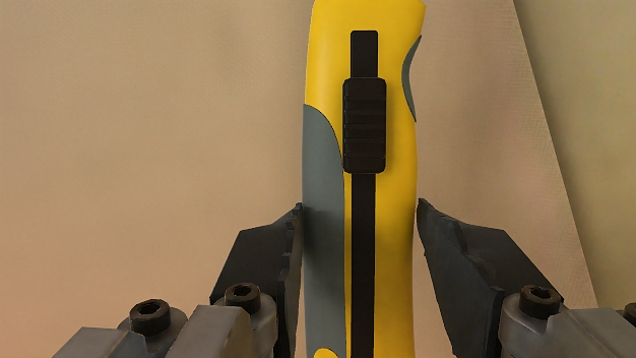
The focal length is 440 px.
Is point (249,265) at less than 5 cm from the camera?
no

Need to know the nearer one: point (412,184) or point (197,33). Tell me briefly.
Between point (412,184) and point (197,33), the one more in the foreground is point (412,184).

Give me the depth of point (625,40). Tell me briefly.
Looking through the camera, point (625,40) is about 19.5 cm away.

